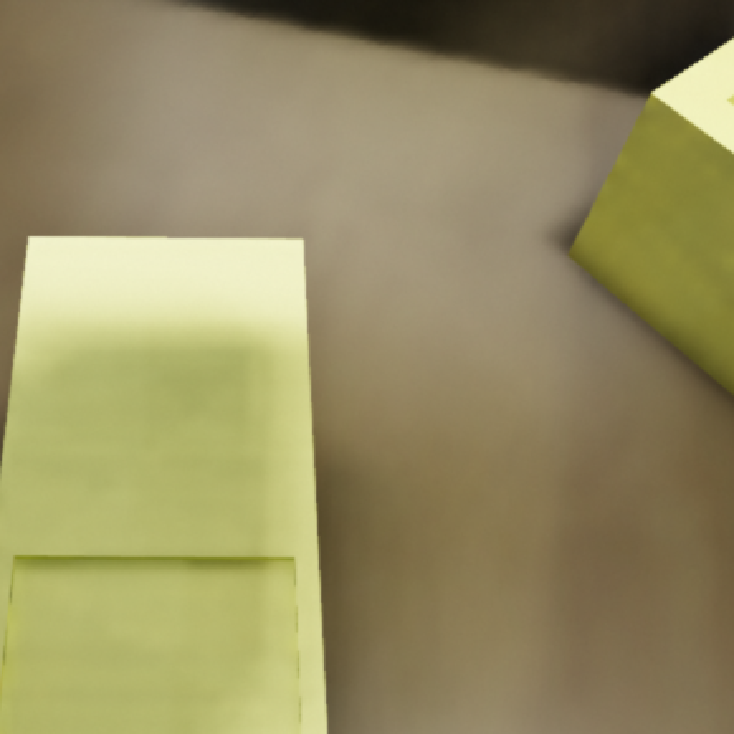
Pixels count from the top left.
Need depth of the yellow table leg near column 176, row 723 from the camera. Tell me briefly.
Looks like 3.1 in.
Need depth of the spot at column 377, row 58 from the camera. Tell me briefly.
Looks like 6.6 in.
Need depth of the spot at column 688, row 119 from the camera. Tell me briefly.
Looks like 4.8 in.
